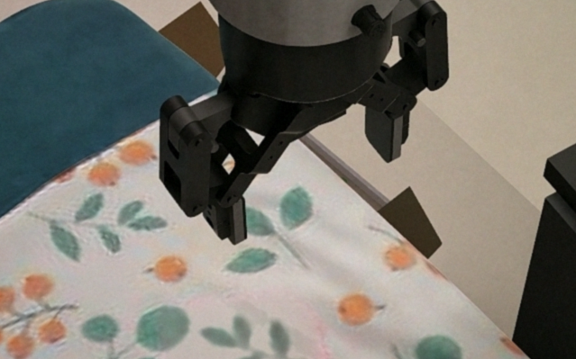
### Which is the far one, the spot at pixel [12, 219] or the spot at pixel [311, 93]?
The spot at pixel [12, 219]

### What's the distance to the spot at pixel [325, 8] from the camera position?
0.75 m

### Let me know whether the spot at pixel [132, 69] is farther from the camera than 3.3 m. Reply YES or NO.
NO

